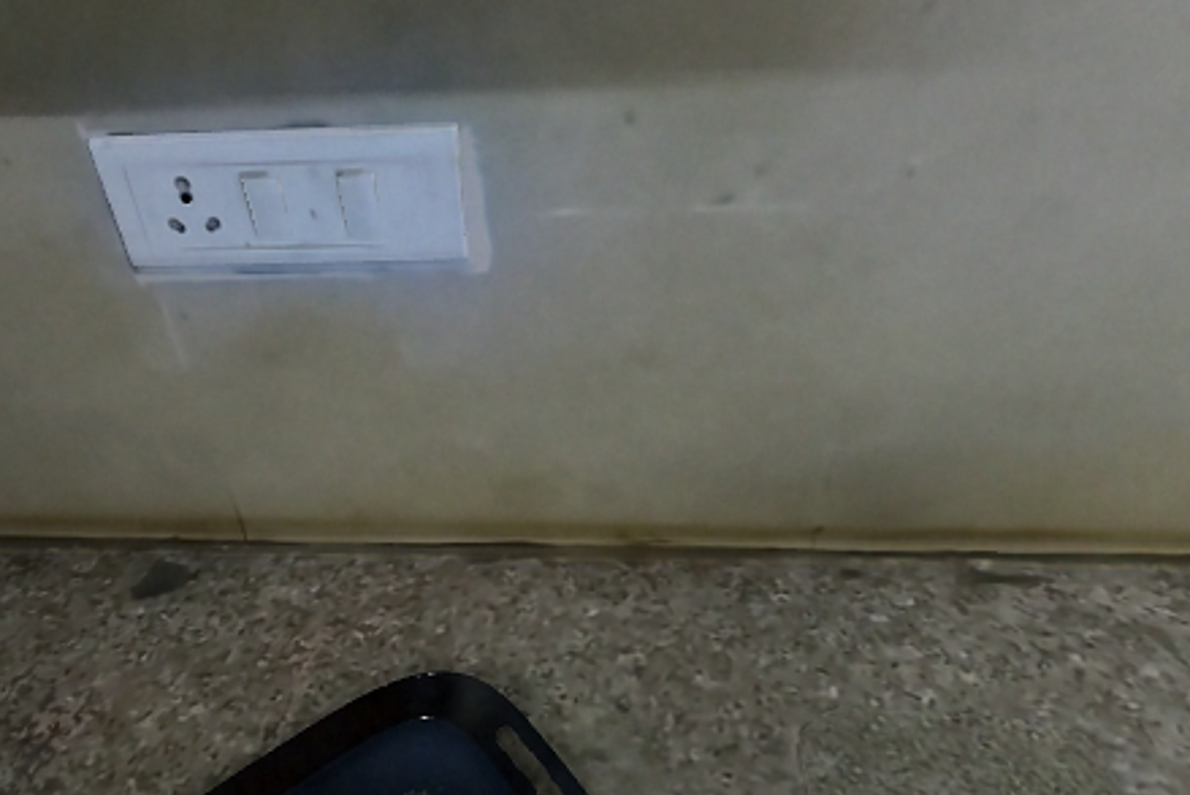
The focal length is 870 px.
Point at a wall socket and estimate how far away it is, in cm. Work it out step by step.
Position in the image: (226, 210)
Edge pixels: (111, 204), (462, 189)
Span in pixels = sqrt((462 - 111)^2 + (204 - 189)^2) = 351 px
Physical span ≈ 21.3 cm
Distance from the camera = focal length * physical span / span in pixels = 870 * 21.3 / 351 = 52.8 cm
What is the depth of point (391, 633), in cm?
64.6
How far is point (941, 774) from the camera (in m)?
0.534
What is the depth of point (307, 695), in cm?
61.1
